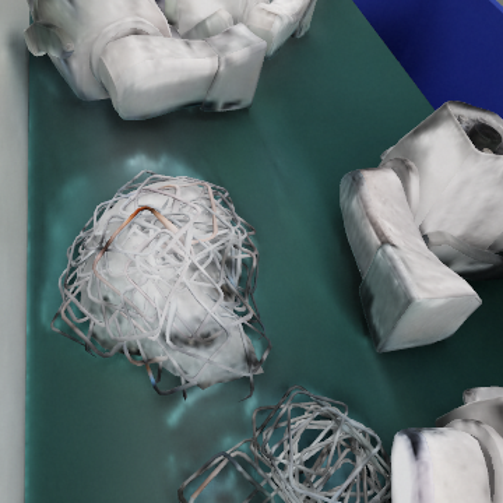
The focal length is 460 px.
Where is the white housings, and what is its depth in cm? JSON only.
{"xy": [80, 34], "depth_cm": 37.0}
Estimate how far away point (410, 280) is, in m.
0.276
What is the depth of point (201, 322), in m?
0.295
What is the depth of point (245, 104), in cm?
44.9
